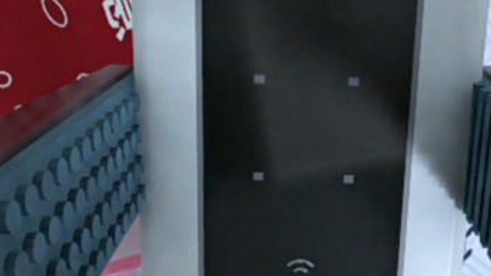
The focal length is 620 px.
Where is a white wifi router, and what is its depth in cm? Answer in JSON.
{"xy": [284, 128], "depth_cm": 10.1}
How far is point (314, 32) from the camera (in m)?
0.097
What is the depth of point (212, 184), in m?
0.104
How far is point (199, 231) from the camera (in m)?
0.106
